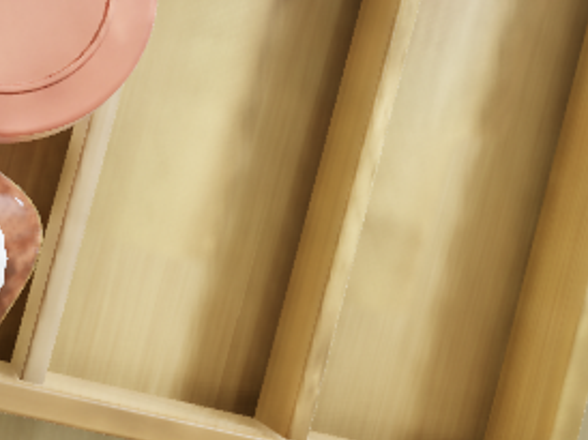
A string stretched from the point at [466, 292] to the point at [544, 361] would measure 34 mm.
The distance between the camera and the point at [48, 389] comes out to 367 mm.
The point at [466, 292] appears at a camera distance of 434 mm.
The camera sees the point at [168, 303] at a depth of 416 mm.
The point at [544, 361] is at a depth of 410 mm.
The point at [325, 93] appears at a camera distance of 424 mm.
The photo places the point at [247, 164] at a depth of 420 mm.
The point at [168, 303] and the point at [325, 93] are 69 mm apart.
